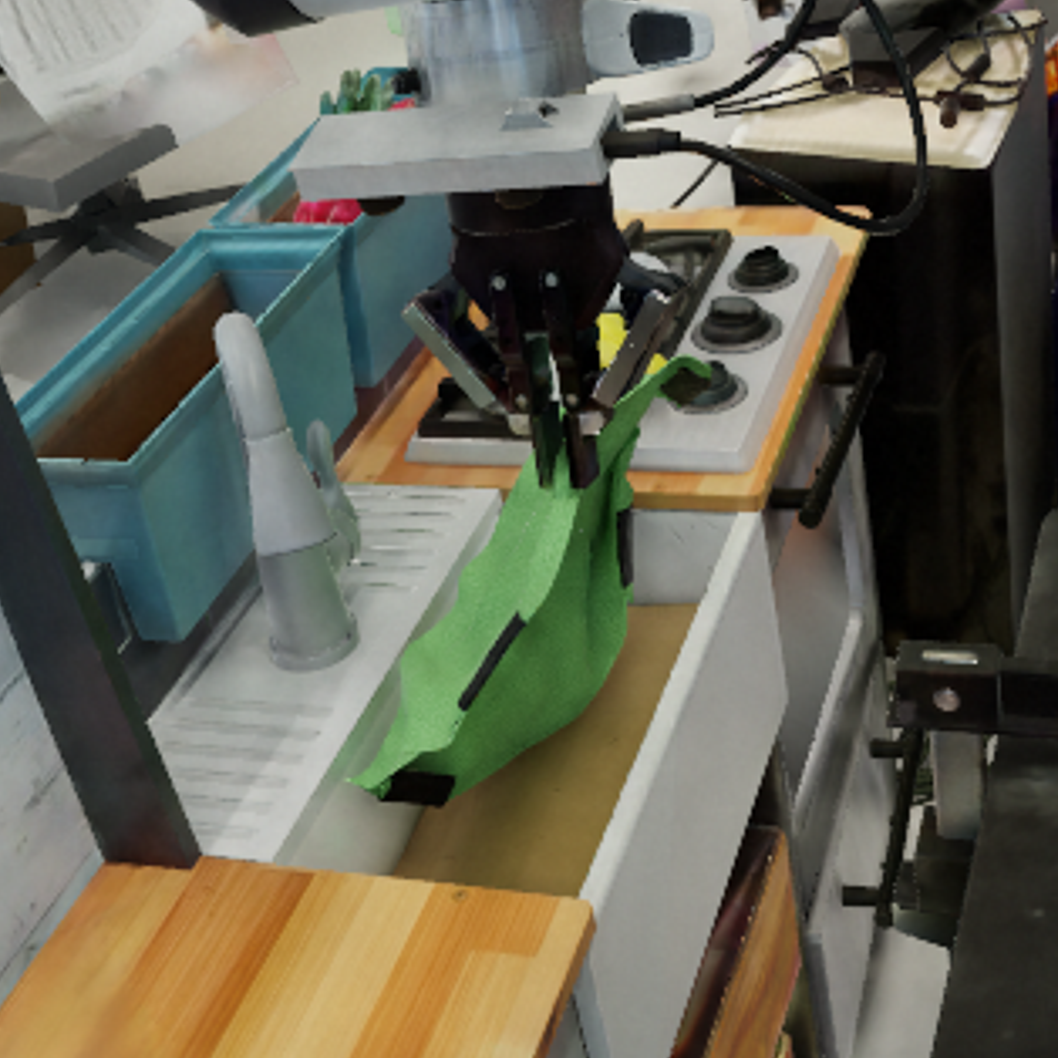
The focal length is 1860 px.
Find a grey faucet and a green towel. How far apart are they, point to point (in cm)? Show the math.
Grey faucet: pixel (277, 473), depth: about 85.7 cm
Green towel: pixel (523, 689), depth: about 103.0 cm
Gap in the image plane: about 16.5 cm
Depth gap = 103.0 - 85.7 = 17.3 cm
Distance = sqrt(gap in the image plane^2 + depth gap^2) = sqrt(16.5^2 + 17.3^2) = 23.9 cm
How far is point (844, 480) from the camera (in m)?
1.416
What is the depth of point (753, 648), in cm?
107.9
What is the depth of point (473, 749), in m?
1.019
